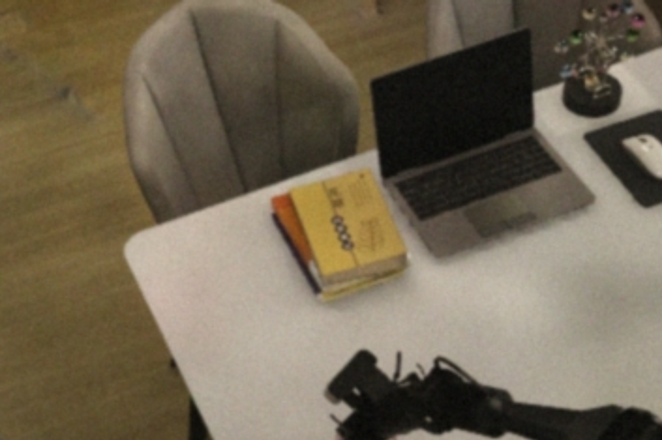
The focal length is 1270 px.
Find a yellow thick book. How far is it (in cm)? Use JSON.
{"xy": [332, 210], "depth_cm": 209.4}
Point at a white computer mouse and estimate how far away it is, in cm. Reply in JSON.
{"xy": [651, 148], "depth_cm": 214.8}
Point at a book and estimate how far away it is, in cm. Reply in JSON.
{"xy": [285, 214], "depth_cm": 213.8}
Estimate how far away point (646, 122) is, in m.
2.228
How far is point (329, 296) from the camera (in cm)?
203.6
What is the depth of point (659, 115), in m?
2.236
